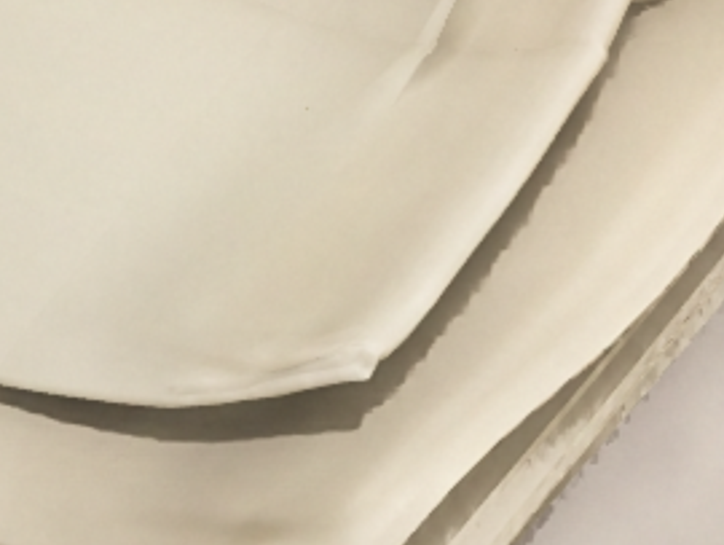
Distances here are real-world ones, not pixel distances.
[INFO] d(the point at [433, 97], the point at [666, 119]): 26 millimeters
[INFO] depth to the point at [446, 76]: 701 millimeters
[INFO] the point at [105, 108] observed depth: 712 millimeters
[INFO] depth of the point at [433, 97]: 699 millimeters
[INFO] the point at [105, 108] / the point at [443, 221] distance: 57 millimeters
